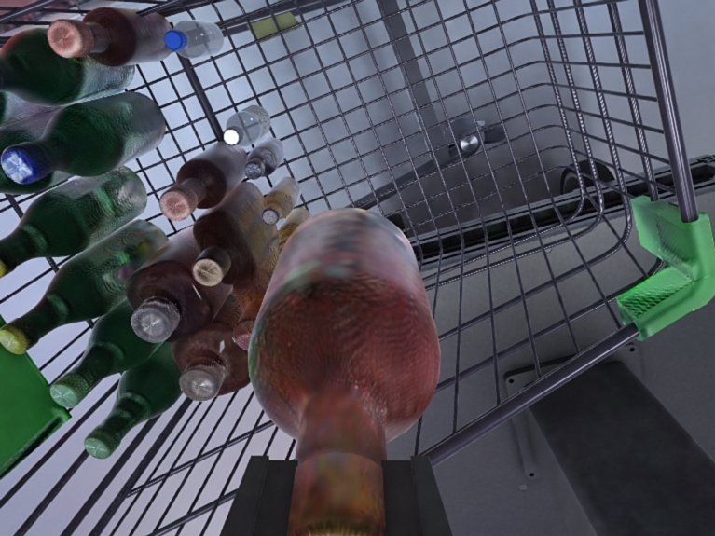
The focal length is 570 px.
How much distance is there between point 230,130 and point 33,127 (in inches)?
7.27

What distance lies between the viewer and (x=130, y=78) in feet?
1.930

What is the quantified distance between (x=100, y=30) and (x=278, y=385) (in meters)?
0.396

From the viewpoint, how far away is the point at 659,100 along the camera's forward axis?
1.172ft

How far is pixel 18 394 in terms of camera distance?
20.21 inches

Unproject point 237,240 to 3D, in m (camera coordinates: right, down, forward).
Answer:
(-0.112, -0.026, 0.531)

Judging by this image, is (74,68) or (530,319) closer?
(74,68)

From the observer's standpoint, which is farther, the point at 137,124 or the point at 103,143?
the point at 137,124

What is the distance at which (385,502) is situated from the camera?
0.434 feet

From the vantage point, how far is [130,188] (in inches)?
23.94

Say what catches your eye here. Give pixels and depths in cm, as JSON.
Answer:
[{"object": "green bottle", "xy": [126, 130], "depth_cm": 52.4}, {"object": "reddish-brown bottle", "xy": [358, 307], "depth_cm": 18.8}, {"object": "grey wire shopping cart", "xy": [667, 296], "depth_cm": 39.0}]

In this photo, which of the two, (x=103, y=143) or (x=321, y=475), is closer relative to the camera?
(x=321, y=475)

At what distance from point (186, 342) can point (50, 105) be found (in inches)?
9.68

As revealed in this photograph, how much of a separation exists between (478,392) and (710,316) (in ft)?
1.026

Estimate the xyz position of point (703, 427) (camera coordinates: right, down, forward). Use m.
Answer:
(0.483, 0.223, 0.799)

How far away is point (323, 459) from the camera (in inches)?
5.53

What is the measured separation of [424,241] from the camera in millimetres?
801

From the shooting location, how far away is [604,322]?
28.97 inches
